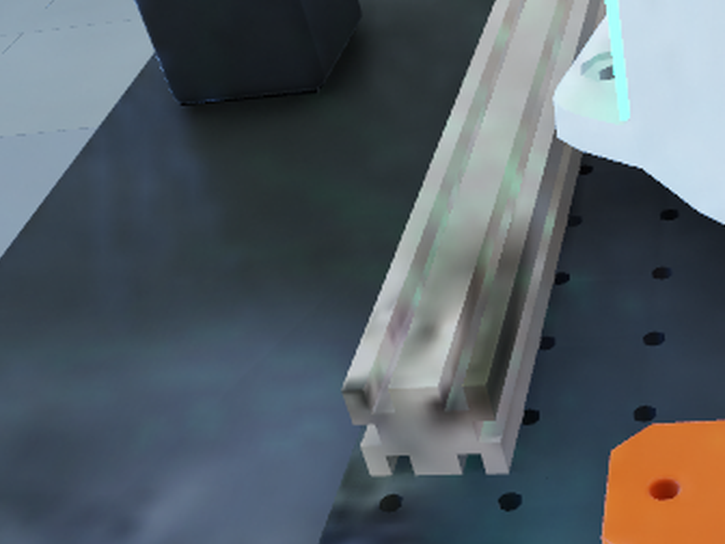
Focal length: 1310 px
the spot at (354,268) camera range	0.371 m
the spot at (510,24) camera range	0.403 m
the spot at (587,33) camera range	0.386 m
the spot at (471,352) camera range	0.276 m
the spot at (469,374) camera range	0.259 m
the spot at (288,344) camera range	0.349 m
